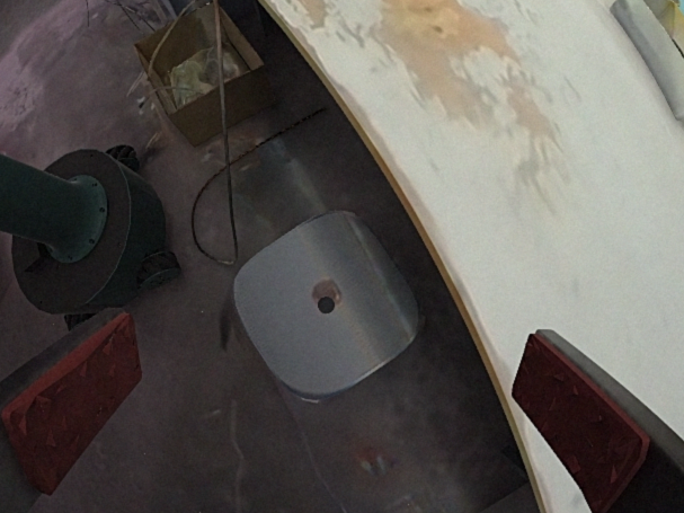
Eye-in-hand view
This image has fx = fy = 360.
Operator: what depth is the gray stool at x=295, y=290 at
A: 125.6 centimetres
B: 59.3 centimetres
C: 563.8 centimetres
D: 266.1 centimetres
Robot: B
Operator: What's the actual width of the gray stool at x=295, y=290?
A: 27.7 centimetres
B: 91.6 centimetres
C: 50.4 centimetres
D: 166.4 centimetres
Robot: A
